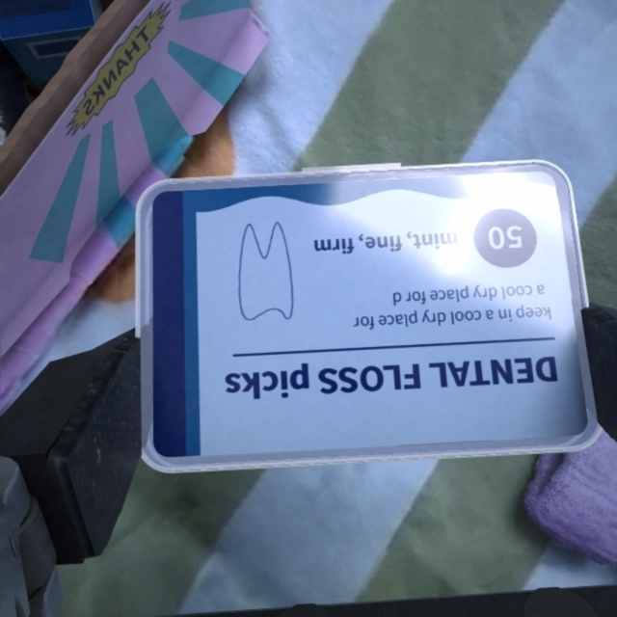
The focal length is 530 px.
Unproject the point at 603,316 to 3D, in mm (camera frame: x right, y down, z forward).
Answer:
(53, 1, 94)

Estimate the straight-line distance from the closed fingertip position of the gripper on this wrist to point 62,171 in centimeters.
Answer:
12.0

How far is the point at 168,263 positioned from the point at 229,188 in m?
0.019

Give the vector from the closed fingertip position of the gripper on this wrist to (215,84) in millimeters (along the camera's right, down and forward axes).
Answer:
(-55, -107, 121)

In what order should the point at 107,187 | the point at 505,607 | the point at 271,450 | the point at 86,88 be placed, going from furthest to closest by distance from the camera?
the point at 107,187 > the point at 86,88 > the point at 271,450 > the point at 505,607

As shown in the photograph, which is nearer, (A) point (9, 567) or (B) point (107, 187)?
(A) point (9, 567)

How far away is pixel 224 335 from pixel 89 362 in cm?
2.4

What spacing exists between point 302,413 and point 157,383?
0.090 ft

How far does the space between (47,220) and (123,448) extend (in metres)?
0.142

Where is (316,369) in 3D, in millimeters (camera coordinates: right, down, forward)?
(2, 11, 98)

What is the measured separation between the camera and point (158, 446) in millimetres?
96

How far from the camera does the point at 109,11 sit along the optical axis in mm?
158

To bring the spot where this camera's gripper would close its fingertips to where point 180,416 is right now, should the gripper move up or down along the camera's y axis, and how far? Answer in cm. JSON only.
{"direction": "down", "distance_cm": 2.2}

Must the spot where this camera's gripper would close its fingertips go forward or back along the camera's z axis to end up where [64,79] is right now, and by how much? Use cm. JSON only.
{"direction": "forward", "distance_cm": 2.4}

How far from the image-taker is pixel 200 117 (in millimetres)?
254

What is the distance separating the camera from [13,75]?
225 mm

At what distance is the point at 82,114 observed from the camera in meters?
0.174

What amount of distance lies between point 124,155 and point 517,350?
0.600 feet

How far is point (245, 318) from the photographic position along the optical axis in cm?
10.0

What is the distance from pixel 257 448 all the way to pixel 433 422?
1.28 inches

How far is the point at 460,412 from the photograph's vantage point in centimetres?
9.7

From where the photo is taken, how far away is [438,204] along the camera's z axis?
4.07 inches

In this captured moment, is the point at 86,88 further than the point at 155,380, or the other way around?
the point at 86,88

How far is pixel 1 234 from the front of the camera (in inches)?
6.91

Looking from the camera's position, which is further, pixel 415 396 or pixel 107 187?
pixel 107 187

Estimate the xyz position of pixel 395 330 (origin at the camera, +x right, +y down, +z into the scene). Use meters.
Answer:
(0.016, 0.004, 0.099)

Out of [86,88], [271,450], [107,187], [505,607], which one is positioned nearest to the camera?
[505,607]
